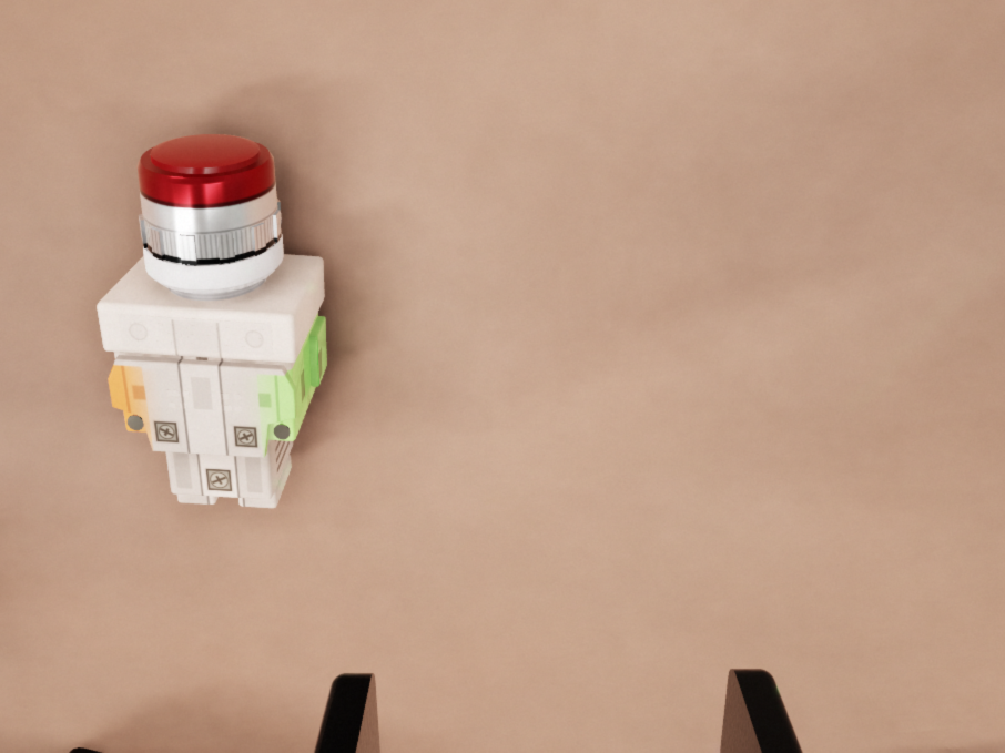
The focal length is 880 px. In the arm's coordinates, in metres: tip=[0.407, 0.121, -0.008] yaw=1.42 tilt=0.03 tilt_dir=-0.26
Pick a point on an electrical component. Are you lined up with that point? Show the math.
Electrical component: at (243, 326)
Going straight down, the gripper lands at: (538, 457)
Gap right in the image ≈ -0.058 m
Gap up in the image ≈ 0.048 m
Image right, in the arm's axes = (cos(yaw), sin(yaw)) = (cos(1.42), sin(1.42)) = (0.150, 0.989)
Image up, in the arm's axes = (-sin(yaw), cos(yaw)) = (-0.989, 0.150)
Move = gap right · image right + gap up · image up = -0.058 · (0.150, 0.989) + 0.048 · (-0.989, 0.150) = (-0.056, -0.050) m
New position = tip + move = (0.407, 0.121) + (-0.056, -0.050) = (0.351, 0.071) m
Distance to move = √((-0.056)² + (-0.050)²) = 0.075 m
Lined up (within 0.02 m)? 0.075 ≥ 0.02, so no
